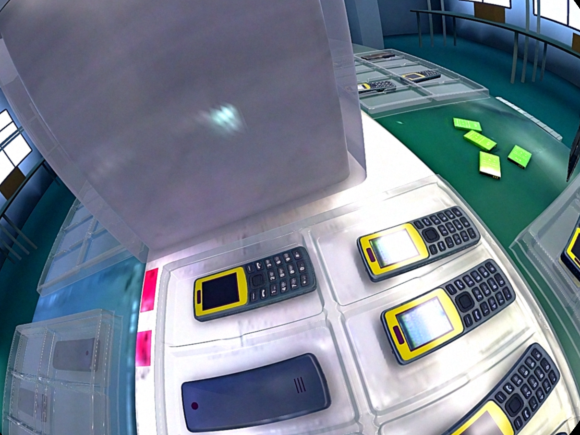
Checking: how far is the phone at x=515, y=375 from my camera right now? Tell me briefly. I'd estimate 10.1cm.
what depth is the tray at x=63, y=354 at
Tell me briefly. Close to 20.9cm.
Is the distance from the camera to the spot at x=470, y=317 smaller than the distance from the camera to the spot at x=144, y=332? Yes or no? Yes
